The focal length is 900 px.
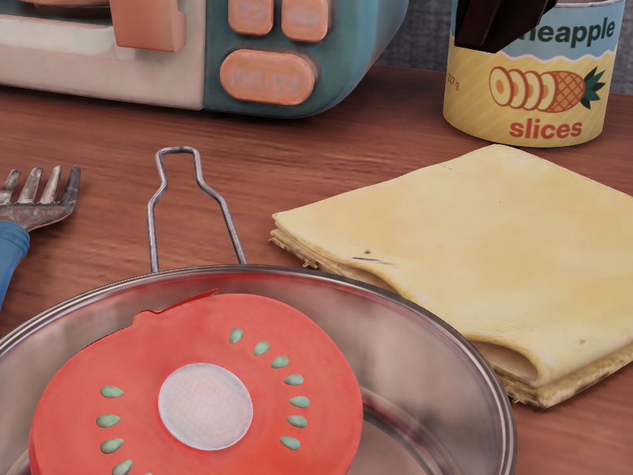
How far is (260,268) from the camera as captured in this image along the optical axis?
198 millimetres

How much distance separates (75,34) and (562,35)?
0.630 ft

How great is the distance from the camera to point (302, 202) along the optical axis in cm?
29.7

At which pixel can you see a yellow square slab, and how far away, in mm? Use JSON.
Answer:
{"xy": [611, 287], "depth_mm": 235}

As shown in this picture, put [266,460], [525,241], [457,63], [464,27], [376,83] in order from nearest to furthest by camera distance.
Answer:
1. [464,27]
2. [266,460]
3. [525,241]
4. [457,63]
5. [376,83]

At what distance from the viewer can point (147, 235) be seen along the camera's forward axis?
0.274 meters

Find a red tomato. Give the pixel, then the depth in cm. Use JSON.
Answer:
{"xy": [242, 384], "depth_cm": 15.9}

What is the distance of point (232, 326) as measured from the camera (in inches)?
6.60

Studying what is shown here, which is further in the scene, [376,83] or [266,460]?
[376,83]

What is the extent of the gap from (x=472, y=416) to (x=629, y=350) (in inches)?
2.68

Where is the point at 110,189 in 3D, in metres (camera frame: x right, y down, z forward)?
(-0.069, -0.016, 0.302)

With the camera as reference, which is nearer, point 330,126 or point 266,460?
point 266,460

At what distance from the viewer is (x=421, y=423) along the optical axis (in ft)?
0.623

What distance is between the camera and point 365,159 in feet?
1.085

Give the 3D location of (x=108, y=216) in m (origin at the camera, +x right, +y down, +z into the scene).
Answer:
(-0.066, -0.007, 0.284)

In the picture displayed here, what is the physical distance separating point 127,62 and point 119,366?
229 millimetres

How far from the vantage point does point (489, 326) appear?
0.715 feet

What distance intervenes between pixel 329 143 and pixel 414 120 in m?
0.045

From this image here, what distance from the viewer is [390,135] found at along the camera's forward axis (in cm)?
35.3
